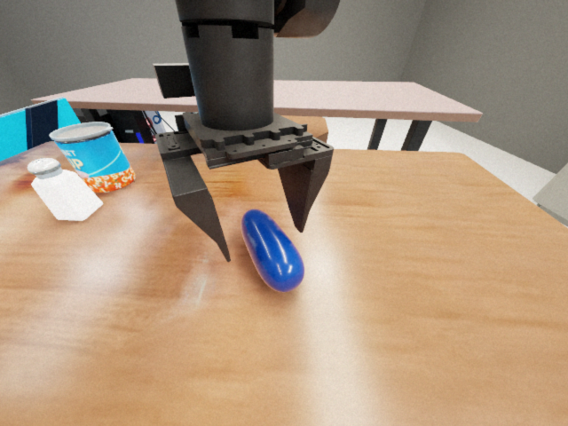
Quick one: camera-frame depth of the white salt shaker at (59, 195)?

228mm.

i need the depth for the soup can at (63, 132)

272mm.

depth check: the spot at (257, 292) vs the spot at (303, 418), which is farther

The spot at (257, 292).

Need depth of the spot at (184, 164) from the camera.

148mm.

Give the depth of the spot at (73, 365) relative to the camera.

139mm.

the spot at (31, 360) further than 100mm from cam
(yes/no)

Yes.

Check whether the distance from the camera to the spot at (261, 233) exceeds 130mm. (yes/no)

Yes.

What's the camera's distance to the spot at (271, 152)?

140mm.

